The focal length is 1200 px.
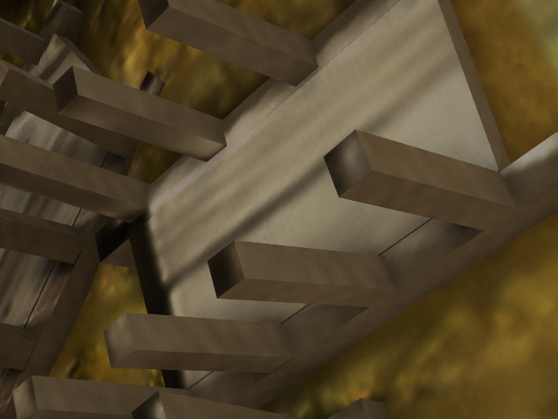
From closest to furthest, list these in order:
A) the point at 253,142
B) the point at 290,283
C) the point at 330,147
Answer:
the point at 290,283
the point at 330,147
the point at 253,142

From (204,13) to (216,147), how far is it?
56mm

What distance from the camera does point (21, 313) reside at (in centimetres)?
41.9

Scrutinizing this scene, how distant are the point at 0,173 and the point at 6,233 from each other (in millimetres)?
46

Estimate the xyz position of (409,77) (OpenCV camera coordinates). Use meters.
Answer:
(0.033, -0.033, 0.304)

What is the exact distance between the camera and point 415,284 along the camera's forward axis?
296mm

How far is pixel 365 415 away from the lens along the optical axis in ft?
0.980

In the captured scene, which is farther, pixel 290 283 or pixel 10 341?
pixel 10 341

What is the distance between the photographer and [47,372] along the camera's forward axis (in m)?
0.417

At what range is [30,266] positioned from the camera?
422 millimetres

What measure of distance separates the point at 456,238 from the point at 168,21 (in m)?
0.089

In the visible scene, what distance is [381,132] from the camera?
1.008ft

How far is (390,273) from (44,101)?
5.30 inches

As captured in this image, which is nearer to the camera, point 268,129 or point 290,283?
point 290,283

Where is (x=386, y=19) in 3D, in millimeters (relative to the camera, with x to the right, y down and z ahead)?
(28, -49, 313)

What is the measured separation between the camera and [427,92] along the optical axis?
0.979 ft

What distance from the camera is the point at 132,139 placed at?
395 millimetres

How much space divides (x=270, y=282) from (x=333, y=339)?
5.4 cm

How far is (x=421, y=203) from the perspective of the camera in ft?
0.835

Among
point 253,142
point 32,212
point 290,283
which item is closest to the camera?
point 290,283

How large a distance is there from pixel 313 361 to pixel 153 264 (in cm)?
6.8

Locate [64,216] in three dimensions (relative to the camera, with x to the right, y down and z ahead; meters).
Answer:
(-0.074, 0.002, 0.414)
